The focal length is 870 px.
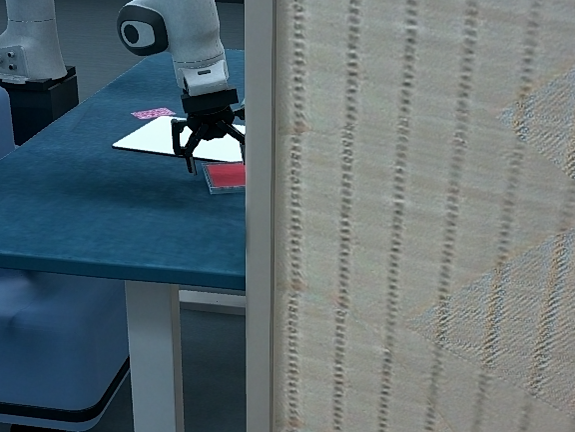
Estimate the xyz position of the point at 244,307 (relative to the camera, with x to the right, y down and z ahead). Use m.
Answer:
(-0.129, 0.273, 2.611)

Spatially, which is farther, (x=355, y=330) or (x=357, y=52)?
(x=355, y=330)

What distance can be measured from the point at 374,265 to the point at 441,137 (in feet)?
0.66

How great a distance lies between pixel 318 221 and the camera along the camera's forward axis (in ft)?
3.81

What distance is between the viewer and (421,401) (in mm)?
1225

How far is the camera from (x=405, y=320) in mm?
1183

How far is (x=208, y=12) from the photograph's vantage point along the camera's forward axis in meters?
1.42

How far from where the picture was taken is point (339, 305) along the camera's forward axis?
1199 mm

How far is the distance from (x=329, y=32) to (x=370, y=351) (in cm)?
44.2

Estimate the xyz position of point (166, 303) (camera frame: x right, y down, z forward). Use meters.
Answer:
(-0.204, 0.147, 1.476)

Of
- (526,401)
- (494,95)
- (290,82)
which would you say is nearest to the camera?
(494,95)

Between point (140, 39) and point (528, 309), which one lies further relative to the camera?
point (140, 39)

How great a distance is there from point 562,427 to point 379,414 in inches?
9.93

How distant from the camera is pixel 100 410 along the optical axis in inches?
74.54

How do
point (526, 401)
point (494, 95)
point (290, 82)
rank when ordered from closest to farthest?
point (494, 95)
point (290, 82)
point (526, 401)

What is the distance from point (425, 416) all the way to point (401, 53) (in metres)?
0.52

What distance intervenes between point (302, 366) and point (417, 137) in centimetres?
37.9

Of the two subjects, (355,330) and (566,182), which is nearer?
(566,182)

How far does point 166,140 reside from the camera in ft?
5.75

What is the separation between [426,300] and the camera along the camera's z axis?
116.5cm

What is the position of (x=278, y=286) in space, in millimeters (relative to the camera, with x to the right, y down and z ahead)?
(-13, 98, 1212)

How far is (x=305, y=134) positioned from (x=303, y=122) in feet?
0.05

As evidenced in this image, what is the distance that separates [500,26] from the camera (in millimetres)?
1007
